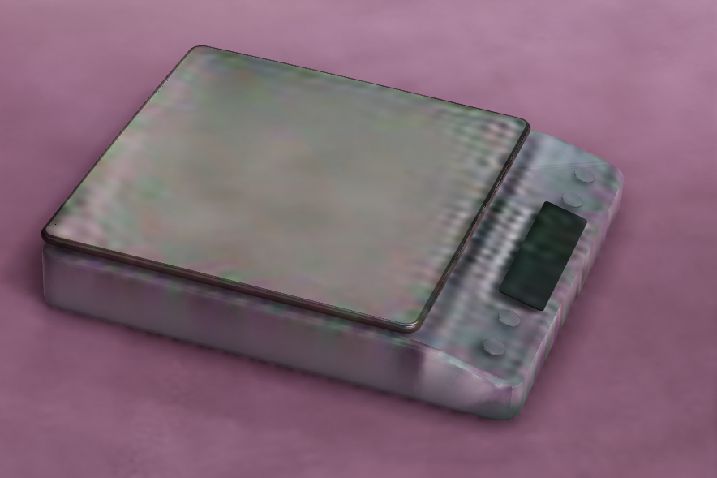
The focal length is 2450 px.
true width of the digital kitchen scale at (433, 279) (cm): 12.5
